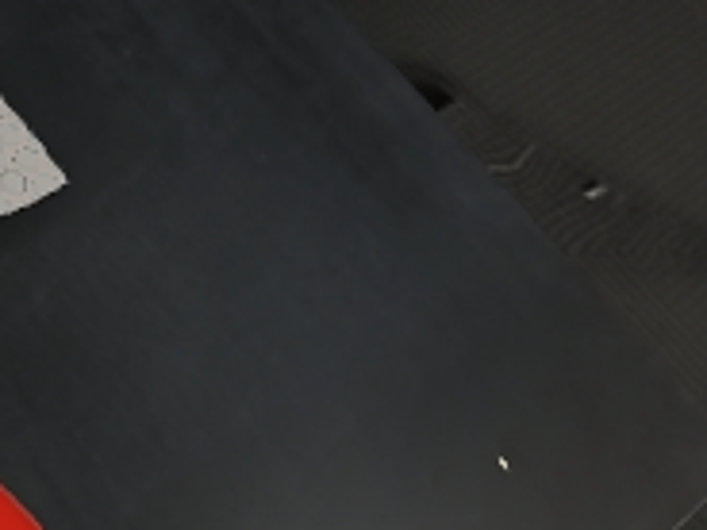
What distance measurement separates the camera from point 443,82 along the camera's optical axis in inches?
67.38

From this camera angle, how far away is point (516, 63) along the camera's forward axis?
1779mm

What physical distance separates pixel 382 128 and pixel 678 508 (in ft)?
0.598

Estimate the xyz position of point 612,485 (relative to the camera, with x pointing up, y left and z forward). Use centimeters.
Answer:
(-8.0, -9.3, 55.1)

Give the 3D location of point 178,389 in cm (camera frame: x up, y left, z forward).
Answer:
(-4.2, 5.9, 49.3)

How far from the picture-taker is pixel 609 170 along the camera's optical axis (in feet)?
5.737

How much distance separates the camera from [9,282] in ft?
1.595

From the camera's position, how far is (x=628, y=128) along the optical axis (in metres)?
1.800

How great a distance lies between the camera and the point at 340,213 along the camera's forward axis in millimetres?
563

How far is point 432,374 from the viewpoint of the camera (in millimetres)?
542

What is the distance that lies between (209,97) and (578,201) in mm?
1176

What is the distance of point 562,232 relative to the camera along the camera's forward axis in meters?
1.667

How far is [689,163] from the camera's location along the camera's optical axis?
1813 mm

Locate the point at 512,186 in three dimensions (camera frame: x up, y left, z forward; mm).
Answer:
(87, -173, 1672)

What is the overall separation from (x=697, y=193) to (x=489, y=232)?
49.20 inches
